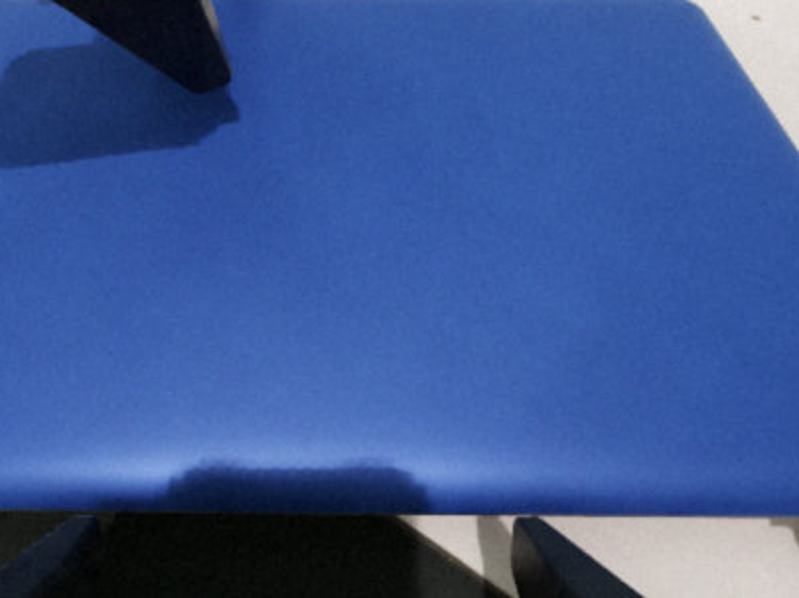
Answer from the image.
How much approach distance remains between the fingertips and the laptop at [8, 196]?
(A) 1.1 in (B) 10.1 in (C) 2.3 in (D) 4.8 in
(C) 2.3 in
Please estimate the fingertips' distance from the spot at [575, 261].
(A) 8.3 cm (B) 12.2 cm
(A) 8.3 cm
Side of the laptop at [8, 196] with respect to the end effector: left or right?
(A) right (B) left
(B) left
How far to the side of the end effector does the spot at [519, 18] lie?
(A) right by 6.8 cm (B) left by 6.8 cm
(A) right by 6.8 cm
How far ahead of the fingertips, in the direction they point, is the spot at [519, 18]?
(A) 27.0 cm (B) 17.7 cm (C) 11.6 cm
(C) 11.6 cm
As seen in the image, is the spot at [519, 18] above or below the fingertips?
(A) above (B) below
(A) above
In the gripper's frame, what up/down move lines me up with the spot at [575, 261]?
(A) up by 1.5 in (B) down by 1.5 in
(A) up by 1.5 in
